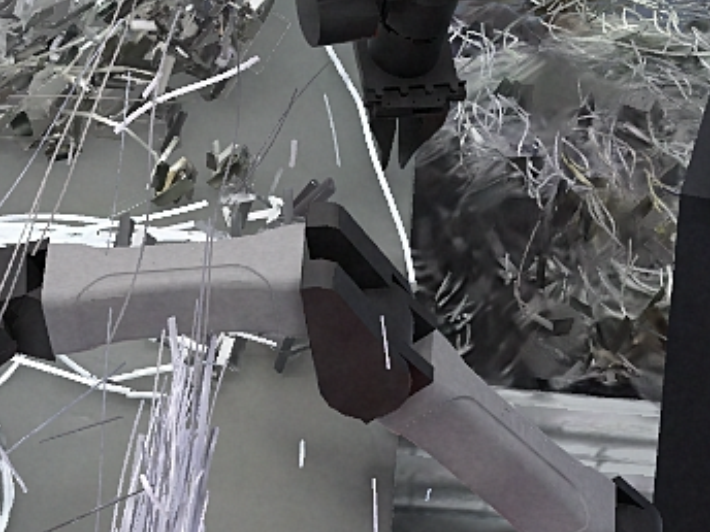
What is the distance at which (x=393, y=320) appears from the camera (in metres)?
3.856

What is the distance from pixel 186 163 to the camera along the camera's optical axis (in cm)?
443.8

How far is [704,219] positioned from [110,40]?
0.495 metres

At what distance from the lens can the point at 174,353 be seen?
143.60 inches

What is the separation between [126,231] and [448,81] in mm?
274

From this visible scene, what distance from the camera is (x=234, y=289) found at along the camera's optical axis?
3.818 meters

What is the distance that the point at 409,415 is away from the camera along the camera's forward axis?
387.7cm

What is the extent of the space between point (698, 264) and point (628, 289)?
42.7 cm

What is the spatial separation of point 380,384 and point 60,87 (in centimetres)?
69.4

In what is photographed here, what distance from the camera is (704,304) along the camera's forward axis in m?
4.556

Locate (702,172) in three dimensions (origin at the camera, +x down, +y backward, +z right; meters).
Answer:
(-0.075, -4.508, 0.277)

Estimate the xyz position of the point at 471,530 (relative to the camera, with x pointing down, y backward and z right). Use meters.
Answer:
(0.238, -5.068, 0.104)

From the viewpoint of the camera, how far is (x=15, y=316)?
3836 mm

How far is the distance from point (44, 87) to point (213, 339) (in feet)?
2.780

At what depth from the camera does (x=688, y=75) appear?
496.2 centimetres

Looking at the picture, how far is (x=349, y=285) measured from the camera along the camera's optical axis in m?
3.812

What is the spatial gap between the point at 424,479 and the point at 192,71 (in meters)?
0.618

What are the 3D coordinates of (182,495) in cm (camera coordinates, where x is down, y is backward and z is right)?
(14.6, -357.9, -10.9)
